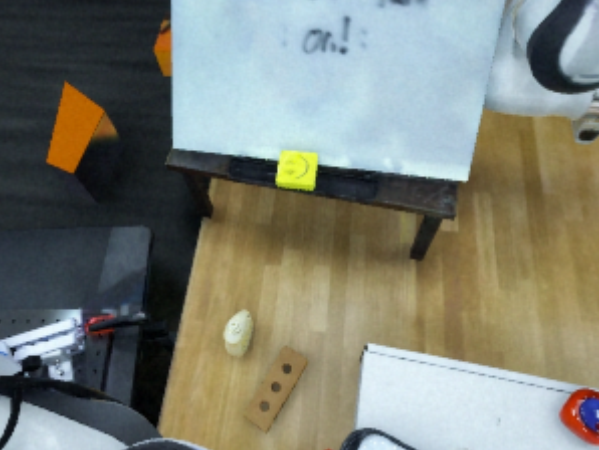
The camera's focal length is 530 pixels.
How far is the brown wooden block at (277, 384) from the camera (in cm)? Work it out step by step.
True size ≈ 11.5 cm
Opposite edges: (254, 423), (297, 353)
Apparent size = √((297 - 254)² + (423 - 353)²) = 82 px
Depth = focal length × true size / apparent size = 530 × 11.5 / 82 = 74.3 cm
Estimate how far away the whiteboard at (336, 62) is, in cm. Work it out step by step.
True size ≈ 39.9 cm
Opposite edges: (173, 59), (492, 65)
Apparent size = √((492 - 173)² + (65 - 59)²) = 319 px
Depth = focal length × true size / apparent size = 530 × 39.9 / 319 = 66.3 cm
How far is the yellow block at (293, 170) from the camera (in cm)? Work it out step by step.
True size ≈ 5.2 cm
Opposite edges: (277, 169), (317, 173)
Apparent size = √((317 - 277)² + (173 - 169)²) = 40 px
Depth = focal length × true size / apparent size = 530 × 5.2 / 40 = 68.9 cm
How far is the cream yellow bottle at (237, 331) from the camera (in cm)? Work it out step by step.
True size ≈ 6.6 cm
Opposite edges: (231, 353), (245, 309)
Apparent size = √((245 - 231)² + (353 - 309)²) = 46 px
Depth = focal length × true size / apparent size = 530 × 6.6 / 46 = 76.0 cm
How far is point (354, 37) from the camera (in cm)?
64.7
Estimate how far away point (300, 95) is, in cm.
68.8
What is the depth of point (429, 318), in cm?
79.2
